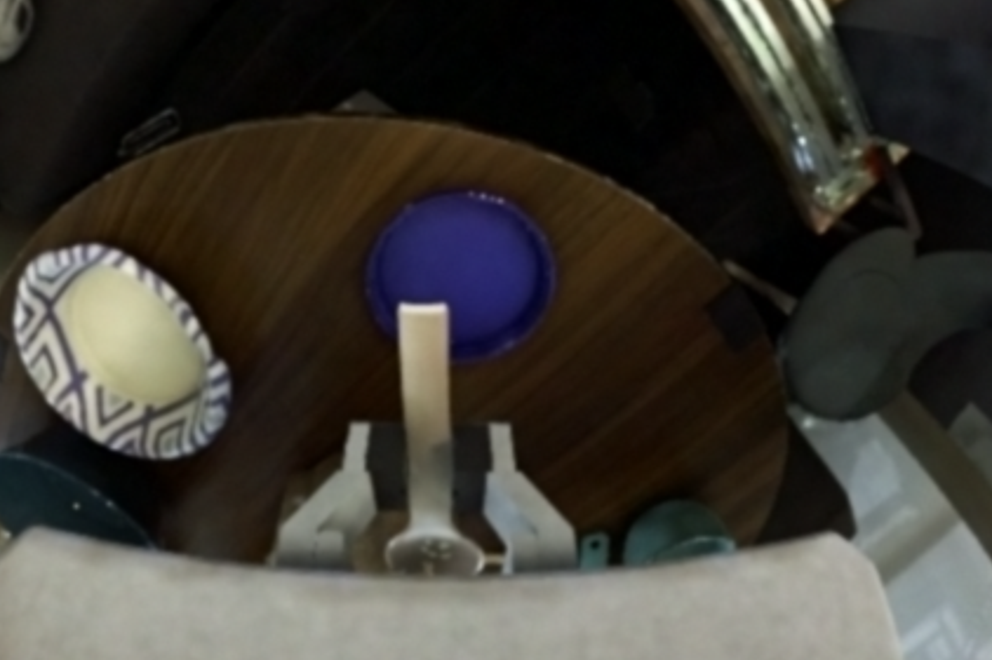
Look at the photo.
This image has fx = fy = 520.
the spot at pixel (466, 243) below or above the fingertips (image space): above
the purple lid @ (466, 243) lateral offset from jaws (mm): 15 right
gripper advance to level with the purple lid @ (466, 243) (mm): 144
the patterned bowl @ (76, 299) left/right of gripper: left
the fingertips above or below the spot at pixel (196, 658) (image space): above
